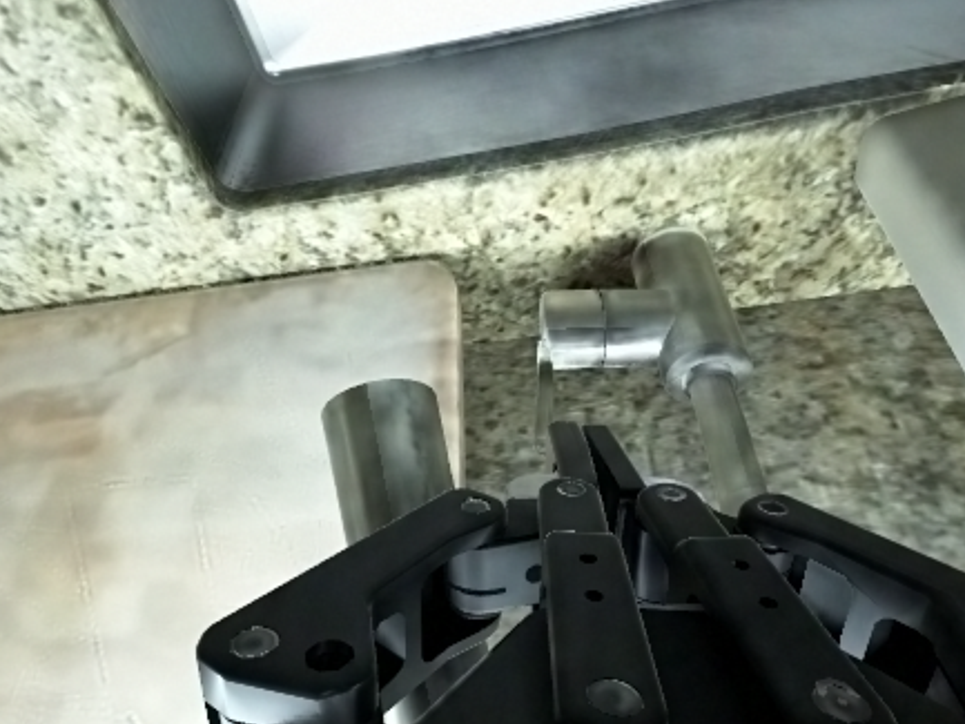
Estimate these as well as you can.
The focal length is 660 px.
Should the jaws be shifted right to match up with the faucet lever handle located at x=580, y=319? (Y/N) Y
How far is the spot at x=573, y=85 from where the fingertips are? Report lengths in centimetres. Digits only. 31.3
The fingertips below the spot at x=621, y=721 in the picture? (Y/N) N
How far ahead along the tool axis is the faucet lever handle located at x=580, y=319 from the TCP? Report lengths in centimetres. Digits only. 19.3
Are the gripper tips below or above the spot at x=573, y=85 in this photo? below
